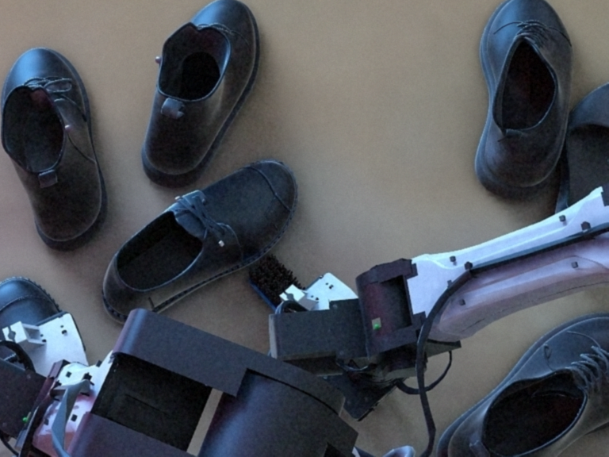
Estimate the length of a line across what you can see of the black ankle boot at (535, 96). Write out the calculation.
Actual size ≈ 9.2 cm
Edges: (489, 95), (570, 98)
Apparent size = √((570 − 489)² + (98 − 95)²) = 81 px
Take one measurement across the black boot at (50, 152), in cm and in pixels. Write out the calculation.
Actual size ≈ 24.6 cm
Edges: (30, 49), (71, 251)
Apparent size = √((71 − 30)² + (251 − 49)²) = 206 px
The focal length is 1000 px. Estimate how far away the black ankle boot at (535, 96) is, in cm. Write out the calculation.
Distance from the camera = focal length × actual size / apparent size = 1000 × 9.2 / 81 = 113.6 cm
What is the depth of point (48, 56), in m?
1.170
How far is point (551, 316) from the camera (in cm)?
107.8
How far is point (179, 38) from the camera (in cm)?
105.7
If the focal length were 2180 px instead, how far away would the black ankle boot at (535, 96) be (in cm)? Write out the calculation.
Distance from the camera = focal length × actual size / apparent size = 2180 × 9.2 / 81 = 247.6 cm
